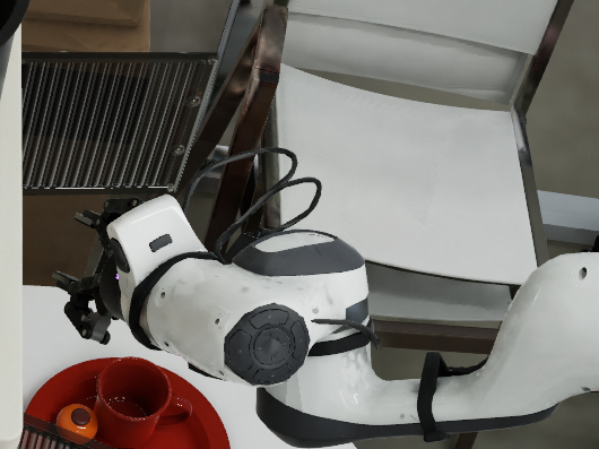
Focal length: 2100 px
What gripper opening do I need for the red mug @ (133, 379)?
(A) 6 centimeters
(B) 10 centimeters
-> B
